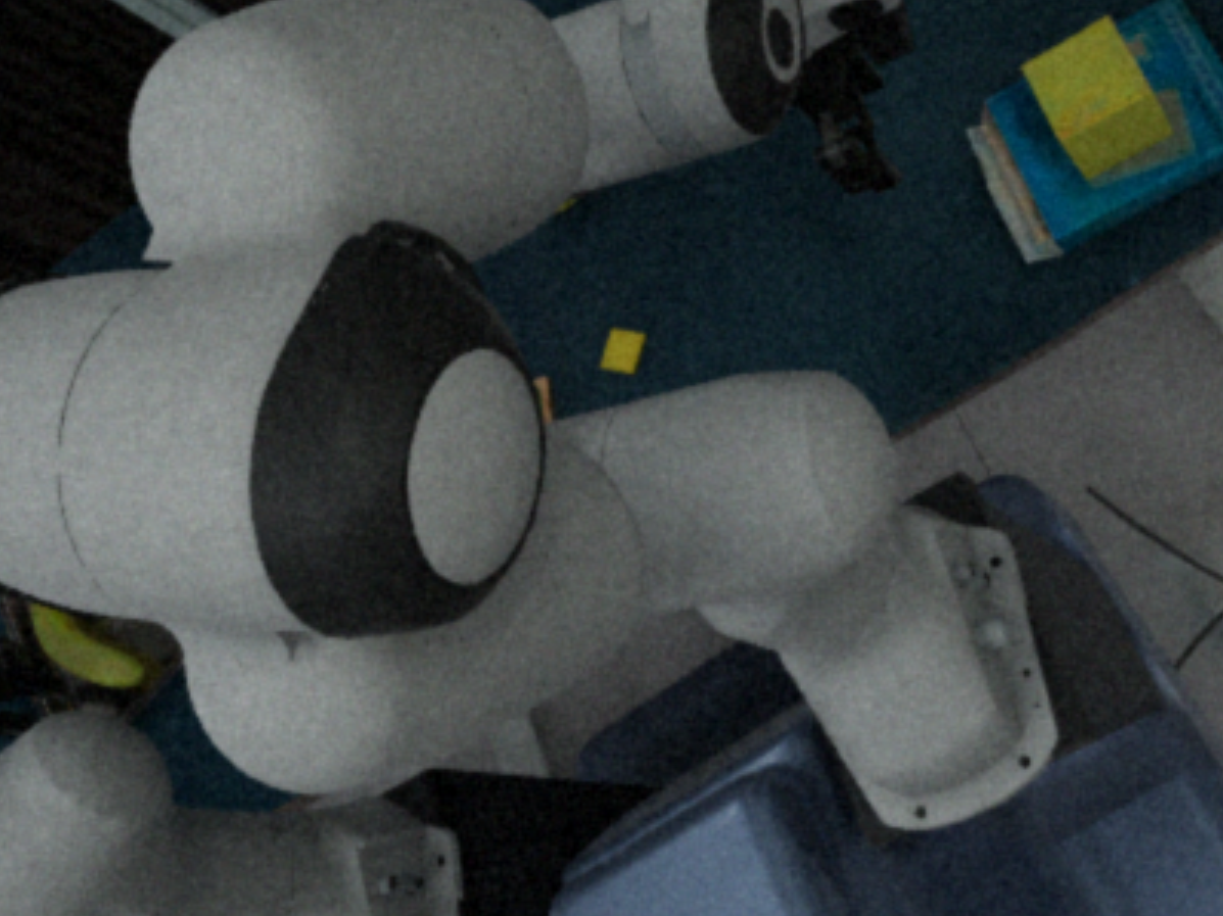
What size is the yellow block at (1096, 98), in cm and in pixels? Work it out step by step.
True size ≈ 9.5 cm
Endpoints: (1063, 41), (1129, 155)
Size in the image = sqrt((1129 - 1063)^2 + (155 - 41)^2) = 132 px
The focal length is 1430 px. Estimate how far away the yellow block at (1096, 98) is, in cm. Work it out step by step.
Distance from the camera = focal length * true size / size in the image = 1430 * 9.5 / 132 = 102.9 cm
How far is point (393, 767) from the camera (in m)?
0.491
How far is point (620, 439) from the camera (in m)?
0.707
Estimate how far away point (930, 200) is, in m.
1.135
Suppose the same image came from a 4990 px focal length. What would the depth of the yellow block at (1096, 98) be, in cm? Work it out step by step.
Distance from the camera = focal length * true size / size in the image = 4990 * 9.5 / 132 = 359.1 cm
